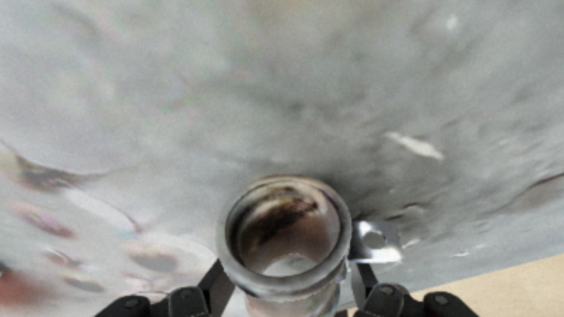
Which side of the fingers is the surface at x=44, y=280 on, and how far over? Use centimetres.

21.0 cm to the left.

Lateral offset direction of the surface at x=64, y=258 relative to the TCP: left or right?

Left.

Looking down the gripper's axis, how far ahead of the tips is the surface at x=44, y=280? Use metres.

0.055 m.

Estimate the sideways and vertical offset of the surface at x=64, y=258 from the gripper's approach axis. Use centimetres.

16.8 cm to the left and 1.3 cm down.

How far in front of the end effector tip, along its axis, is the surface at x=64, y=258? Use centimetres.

3.2 cm.

